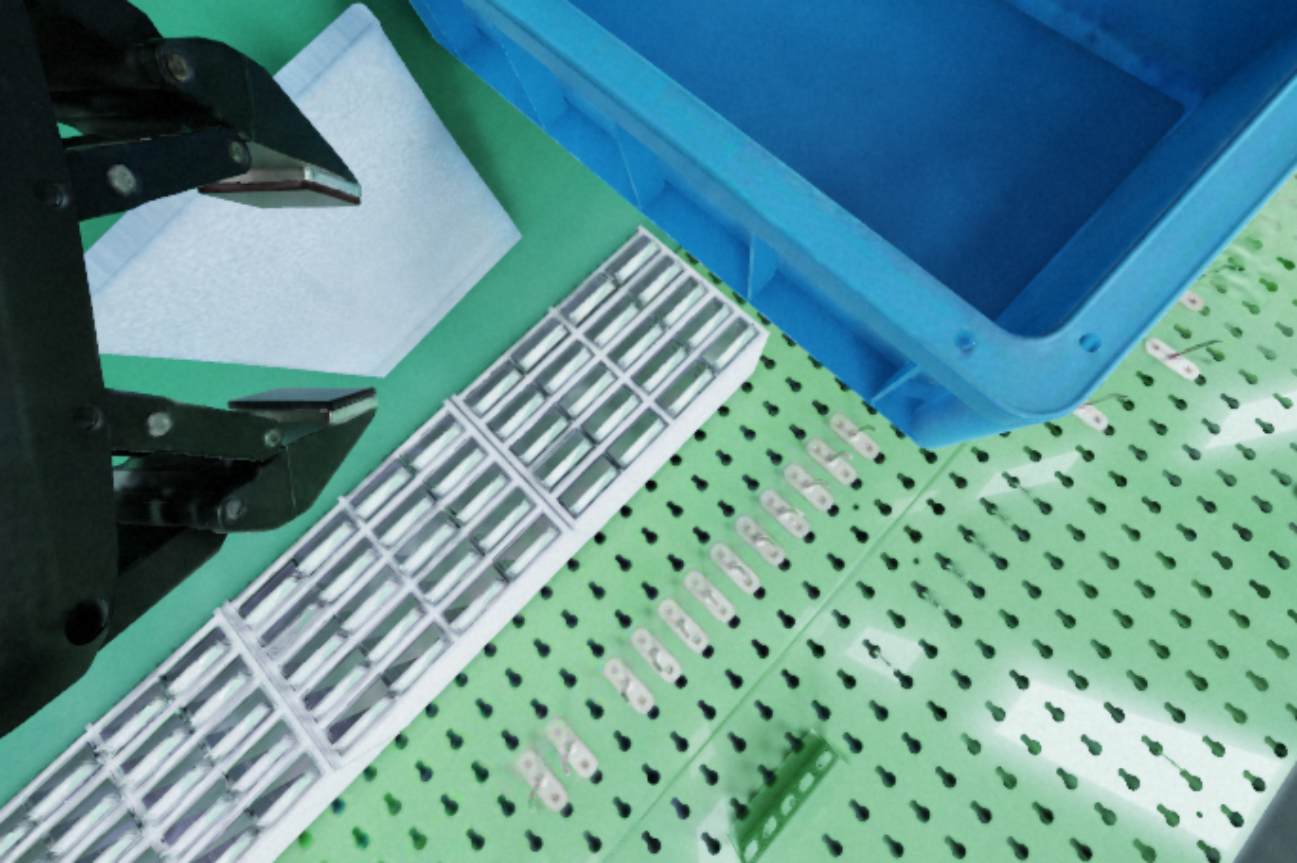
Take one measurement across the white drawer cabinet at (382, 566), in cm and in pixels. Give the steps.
Physical size ≈ 24.0 cm
Edges: (331, 510), (469, 660)
Size in pixels = √((469 − 331)² + (660 − 510)²) = 204 px
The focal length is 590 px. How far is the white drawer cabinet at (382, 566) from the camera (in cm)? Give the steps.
Depth = focal length × physical size ÷ size in pixels = 590 × 24.0 ÷ 204 = 69.4 cm
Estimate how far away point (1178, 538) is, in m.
0.769
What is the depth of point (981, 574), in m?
0.767
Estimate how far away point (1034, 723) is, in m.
0.714
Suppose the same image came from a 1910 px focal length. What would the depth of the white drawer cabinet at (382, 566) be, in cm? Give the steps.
Depth = focal length × physical size ÷ size in pixels = 1910 × 24.0 ÷ 204 = 224.7 cm
